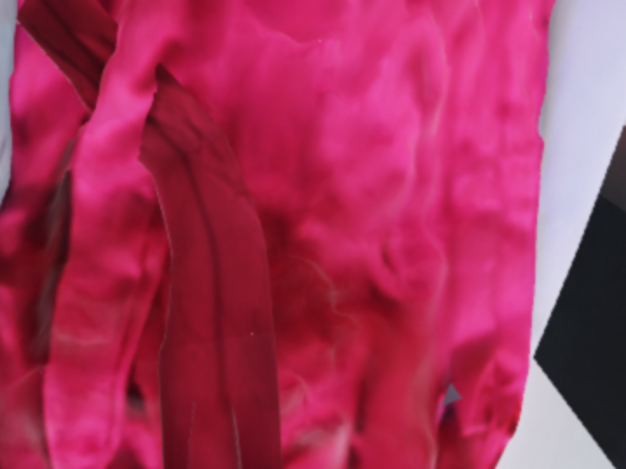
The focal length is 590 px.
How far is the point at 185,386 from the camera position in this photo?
11.7cm

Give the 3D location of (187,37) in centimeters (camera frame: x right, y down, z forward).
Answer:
(-3.6, -5.6, 16.6)

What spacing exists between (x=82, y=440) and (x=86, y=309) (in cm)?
6.0

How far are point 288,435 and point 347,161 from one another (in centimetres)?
9.4

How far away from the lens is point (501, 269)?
0.805 feet

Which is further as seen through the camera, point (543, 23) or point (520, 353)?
point (520, 353)

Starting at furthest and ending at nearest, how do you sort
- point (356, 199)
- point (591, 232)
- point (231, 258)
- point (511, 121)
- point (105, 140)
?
point (591, 232)
point (511, 121)
point (356, 199)
point (105, 140)
point (231, 258)

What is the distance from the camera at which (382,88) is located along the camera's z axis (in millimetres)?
174

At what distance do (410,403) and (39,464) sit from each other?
0.487 feet

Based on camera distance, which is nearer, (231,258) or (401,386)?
(231,258)

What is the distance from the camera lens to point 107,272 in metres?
0.177

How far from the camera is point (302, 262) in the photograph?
18.4cm

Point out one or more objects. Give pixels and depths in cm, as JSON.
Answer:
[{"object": "red fabric strip", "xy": [199, 346], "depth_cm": 12.0}]

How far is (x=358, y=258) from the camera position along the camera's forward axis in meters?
0.209

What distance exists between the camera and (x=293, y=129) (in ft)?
0.595

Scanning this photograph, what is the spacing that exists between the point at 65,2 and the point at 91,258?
0.075 m

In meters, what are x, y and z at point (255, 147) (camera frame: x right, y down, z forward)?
(-0.019, -0.028, 0.192)

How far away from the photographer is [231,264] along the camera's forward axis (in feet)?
0.453
